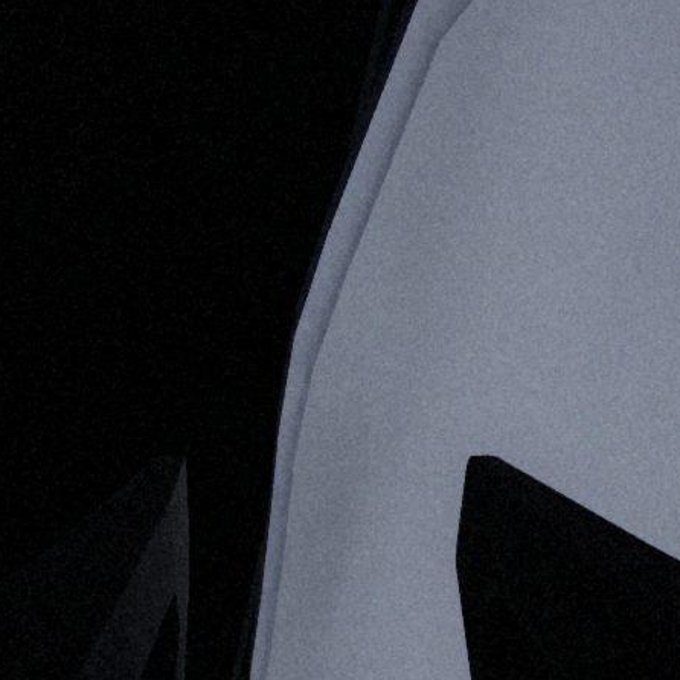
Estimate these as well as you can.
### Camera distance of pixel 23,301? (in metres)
1.032 metres

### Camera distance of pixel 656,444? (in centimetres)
13.8 centimetres

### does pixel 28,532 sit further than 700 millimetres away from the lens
Yes

